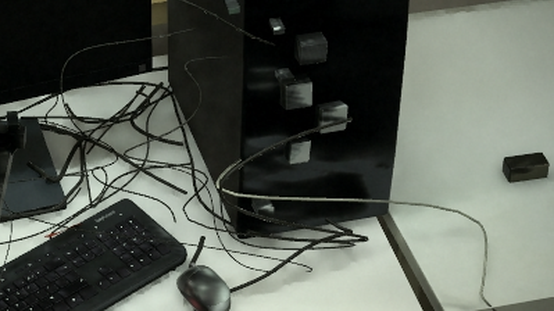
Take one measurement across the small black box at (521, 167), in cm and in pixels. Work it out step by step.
Actual size ≈ 7.4 cm
Edges: (502, 170), (549, 164)
Size in the image = √((549 - 502)² + (170 - 164)²) = 47 px
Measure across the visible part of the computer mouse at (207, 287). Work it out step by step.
Actual size ≈ 6.1 cm
Edges: (191, 305), (219, 276)
Size in the image = √((219 - 191)² + (305 - 276)²) = 40 px
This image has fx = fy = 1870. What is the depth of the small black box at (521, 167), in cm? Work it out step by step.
Depth = focal length · actual size / size in the image = 1870 · 7.4 / 47 = 294.4 cm
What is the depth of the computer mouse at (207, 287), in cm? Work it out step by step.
Depth = focal length · actual size / size in the image = 1870 · 6.1 / 40 = 285.2 cm
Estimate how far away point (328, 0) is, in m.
2.66
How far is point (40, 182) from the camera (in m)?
2.99
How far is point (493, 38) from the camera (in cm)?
331.0
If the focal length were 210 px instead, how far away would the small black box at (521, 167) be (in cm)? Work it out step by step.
Depth = focal length · actual size / size in the image = 210 · 7.4 / 47 = 33.1 cm
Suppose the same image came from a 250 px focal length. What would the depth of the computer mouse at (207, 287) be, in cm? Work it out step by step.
Depth = focal length · actual size / size in the image = 250 · 6.1 / 40 = 38.1 cm
